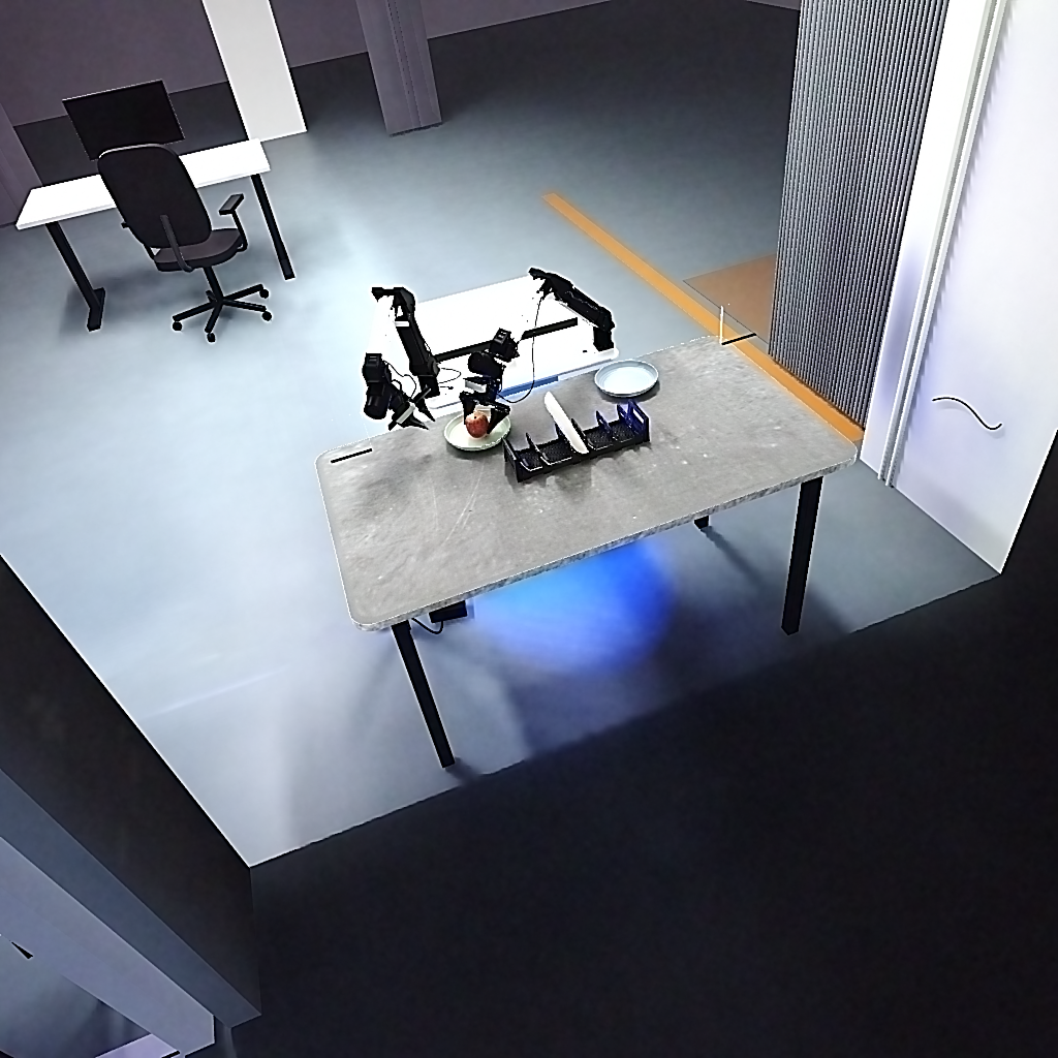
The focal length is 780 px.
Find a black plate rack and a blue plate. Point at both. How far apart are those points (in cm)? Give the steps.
Black plate rack: at (605, 433), depth ~ 223.5 cm
Blue plate: at (642, 378), depth ~ 243.9 cm
Offset in the image plane ~ 23.7 cm
Depth offset = 243.9 - 223.5 = 20.4 cm
Straight-line distance = sqrt(offset in the image plane**2 + depth offset**2) = sqrt(23.7**2 + 20.4**2) = 31.3 cm
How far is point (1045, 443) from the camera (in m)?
2.312
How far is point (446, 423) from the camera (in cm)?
239.7
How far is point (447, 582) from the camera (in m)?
1.878
